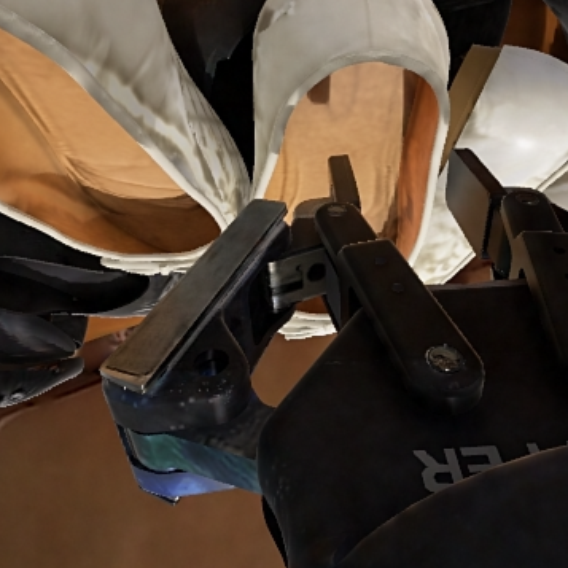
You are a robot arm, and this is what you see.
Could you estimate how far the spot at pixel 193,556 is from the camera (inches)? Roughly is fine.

22 inches

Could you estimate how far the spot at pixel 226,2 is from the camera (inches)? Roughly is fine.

7 inches

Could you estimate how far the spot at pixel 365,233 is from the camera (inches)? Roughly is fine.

4 inches

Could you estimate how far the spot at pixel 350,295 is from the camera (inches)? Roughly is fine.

4 inches

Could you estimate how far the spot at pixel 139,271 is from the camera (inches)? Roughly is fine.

10 inches

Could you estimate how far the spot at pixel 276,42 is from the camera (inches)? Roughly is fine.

5 inches

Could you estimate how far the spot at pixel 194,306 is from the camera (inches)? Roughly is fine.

4 inches

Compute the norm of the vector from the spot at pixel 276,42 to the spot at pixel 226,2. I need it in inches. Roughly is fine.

2 inches

